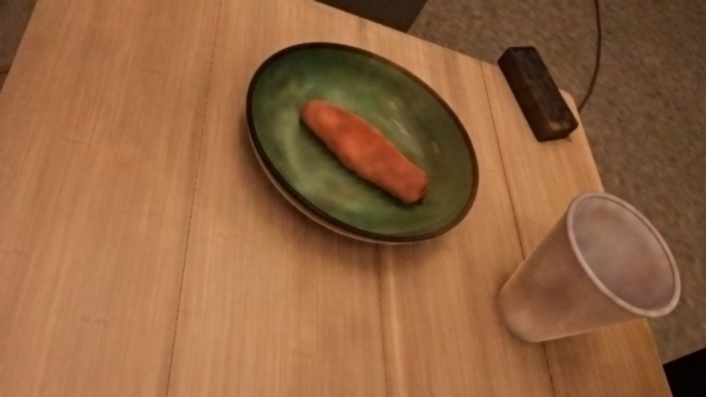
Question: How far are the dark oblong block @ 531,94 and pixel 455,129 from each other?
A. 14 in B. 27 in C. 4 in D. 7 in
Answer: D

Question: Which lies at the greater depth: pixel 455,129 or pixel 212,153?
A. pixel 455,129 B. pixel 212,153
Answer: A

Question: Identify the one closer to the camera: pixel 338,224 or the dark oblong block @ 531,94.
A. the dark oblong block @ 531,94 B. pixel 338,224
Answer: B

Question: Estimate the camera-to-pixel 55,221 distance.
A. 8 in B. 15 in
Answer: B

